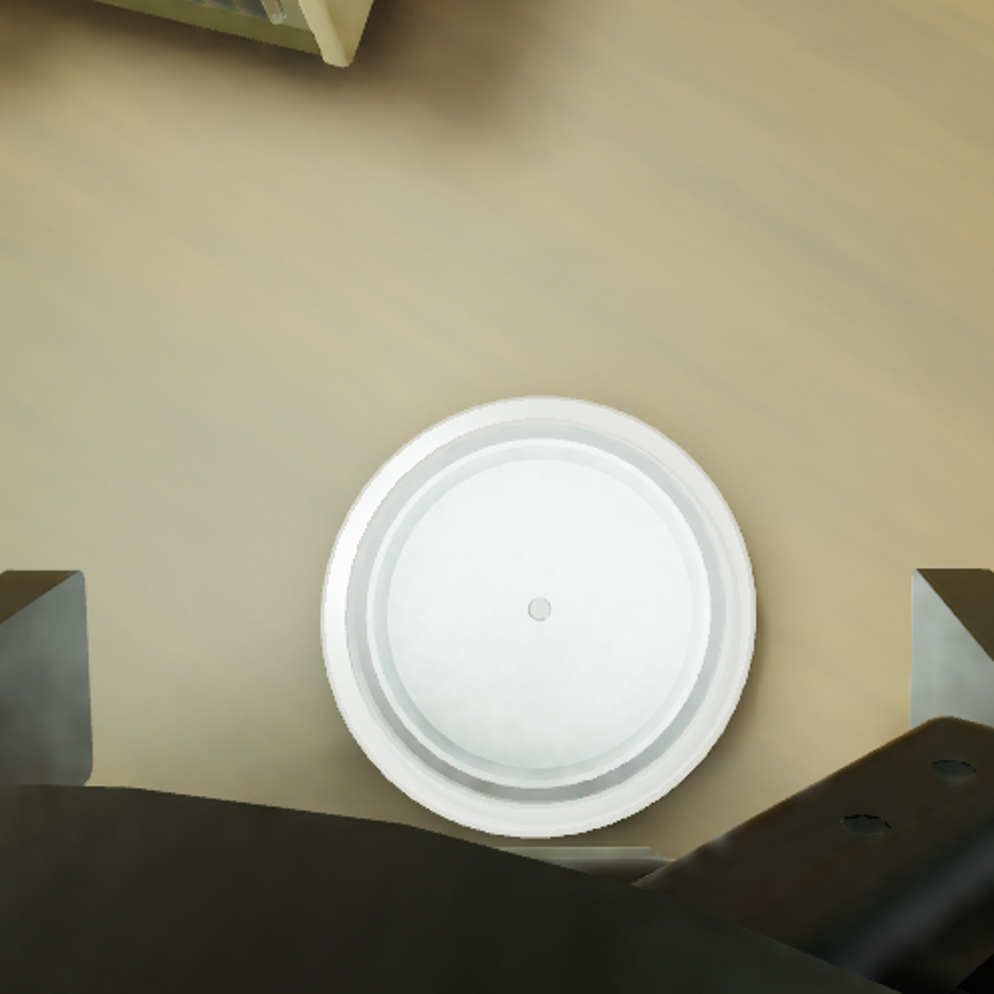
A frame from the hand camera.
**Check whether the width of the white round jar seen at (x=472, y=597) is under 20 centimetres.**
Yes.

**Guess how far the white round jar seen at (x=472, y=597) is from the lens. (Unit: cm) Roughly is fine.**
23

